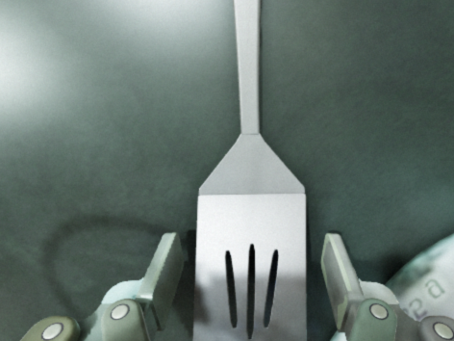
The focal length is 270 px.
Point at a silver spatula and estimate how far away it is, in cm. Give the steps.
Position in the image: (227, 200)
Endpoints: (206, 180), (298, 180)
Apparent size = 298 - 206 = 92 px
Physical size ≈ 4.5 cm
Depth = focal length × physical size / apparent size = 270 × 4.5 / 92 = 13.2 cm
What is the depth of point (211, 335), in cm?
12.5
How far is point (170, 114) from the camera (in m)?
0.124
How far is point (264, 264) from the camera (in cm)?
13.0
